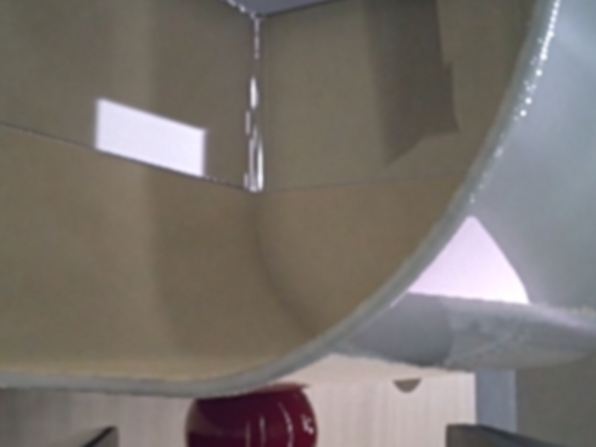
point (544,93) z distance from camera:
8 cm
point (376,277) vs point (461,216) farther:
Point (376,277)
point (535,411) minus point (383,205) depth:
133 cm
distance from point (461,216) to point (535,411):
160 cm
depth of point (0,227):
17 cm
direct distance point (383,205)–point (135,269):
8 cm
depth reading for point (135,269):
20 cm
